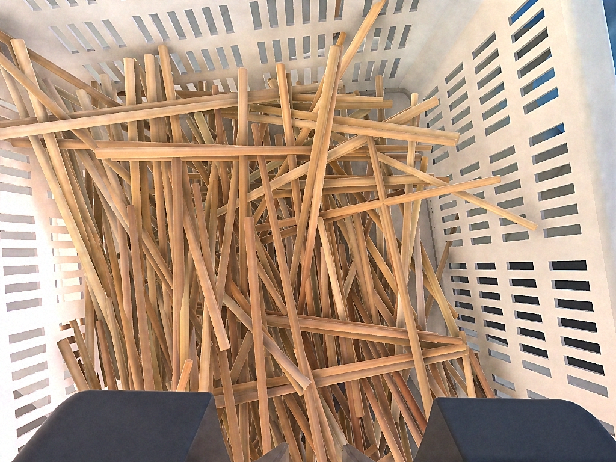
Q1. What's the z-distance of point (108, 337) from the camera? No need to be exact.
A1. 31 centimetres

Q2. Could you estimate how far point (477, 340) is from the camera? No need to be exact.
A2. 33 centimetres

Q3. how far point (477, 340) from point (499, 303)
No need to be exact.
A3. 5 centimetres

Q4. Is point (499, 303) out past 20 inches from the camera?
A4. no

